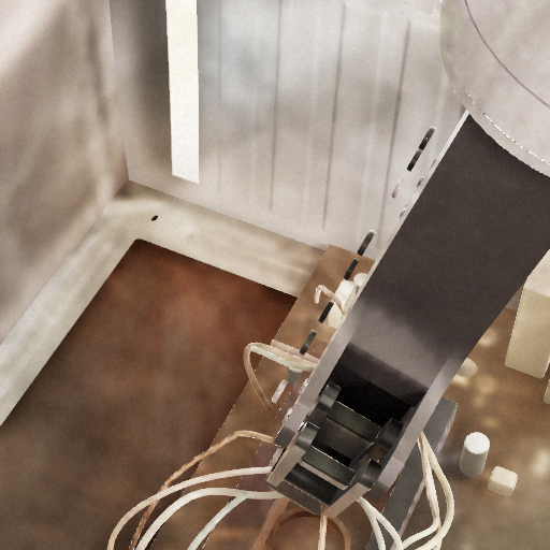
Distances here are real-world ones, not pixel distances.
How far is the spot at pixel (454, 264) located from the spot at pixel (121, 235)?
Approximately 232 mm

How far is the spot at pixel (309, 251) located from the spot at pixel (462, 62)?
Approximately 244 mm

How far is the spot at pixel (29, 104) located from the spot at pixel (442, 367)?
Approximately 182 mm

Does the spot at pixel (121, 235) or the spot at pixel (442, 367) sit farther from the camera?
The spot at pixel (121, 235)

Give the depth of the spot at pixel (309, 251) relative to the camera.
Approximately 454 mm

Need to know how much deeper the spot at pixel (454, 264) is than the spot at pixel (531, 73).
Approximately 44 mm

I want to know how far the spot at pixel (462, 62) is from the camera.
Approximately 212 mm

